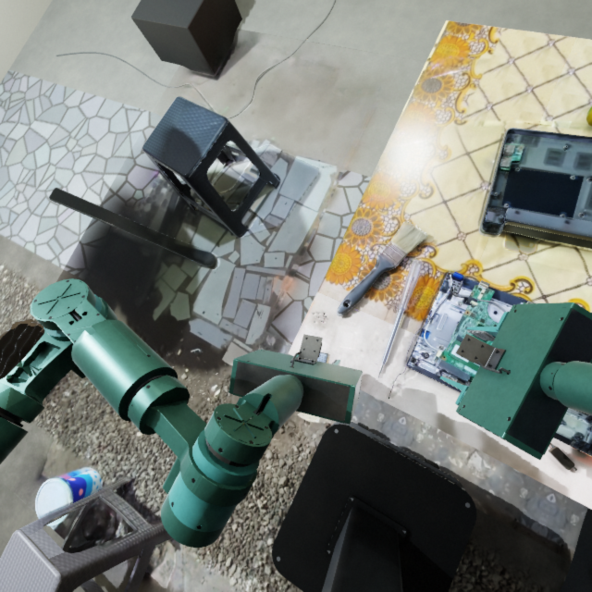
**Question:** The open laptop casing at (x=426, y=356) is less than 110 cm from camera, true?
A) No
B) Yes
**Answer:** B) Yes

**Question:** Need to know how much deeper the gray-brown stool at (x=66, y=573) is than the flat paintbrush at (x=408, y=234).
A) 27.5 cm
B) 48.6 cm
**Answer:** B) 48.6 cm

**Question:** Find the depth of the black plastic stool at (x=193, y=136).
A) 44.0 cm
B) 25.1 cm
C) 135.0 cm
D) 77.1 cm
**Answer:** C) 135.0 cm

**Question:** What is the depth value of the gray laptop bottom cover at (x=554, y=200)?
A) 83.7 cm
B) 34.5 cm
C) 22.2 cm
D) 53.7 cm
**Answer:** D) 53.7 cm

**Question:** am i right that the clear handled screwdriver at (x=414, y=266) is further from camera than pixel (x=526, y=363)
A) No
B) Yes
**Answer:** B) Yes

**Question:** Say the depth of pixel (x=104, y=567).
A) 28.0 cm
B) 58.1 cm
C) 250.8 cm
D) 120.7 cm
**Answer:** D) 120.7 cm

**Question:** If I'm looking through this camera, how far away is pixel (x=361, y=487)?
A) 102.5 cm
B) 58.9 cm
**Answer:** A) 102.5 cm

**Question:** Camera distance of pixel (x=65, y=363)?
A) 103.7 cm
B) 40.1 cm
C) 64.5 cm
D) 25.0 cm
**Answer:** B) 40.1 cm

